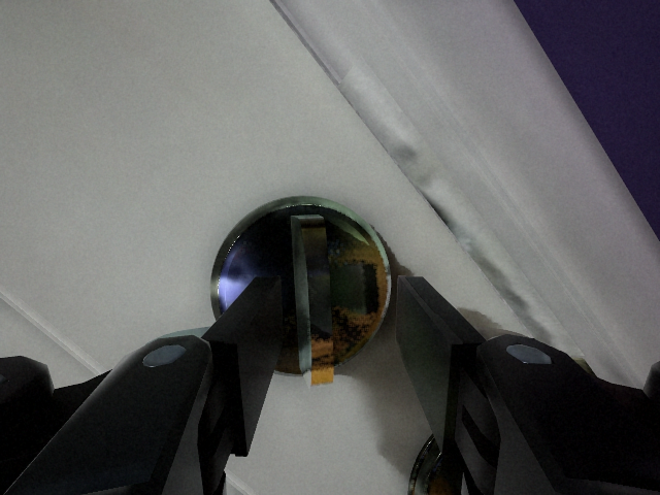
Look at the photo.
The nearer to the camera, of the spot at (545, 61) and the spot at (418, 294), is the spot at (418, 294).
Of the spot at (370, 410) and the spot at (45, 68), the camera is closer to the spot at (45, 68).
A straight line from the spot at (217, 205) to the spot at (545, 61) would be 4 inches long.
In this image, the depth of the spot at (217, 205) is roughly 4 inches.
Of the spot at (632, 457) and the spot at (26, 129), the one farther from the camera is the spot at (26, 129).
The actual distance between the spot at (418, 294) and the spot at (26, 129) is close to 5 inches.
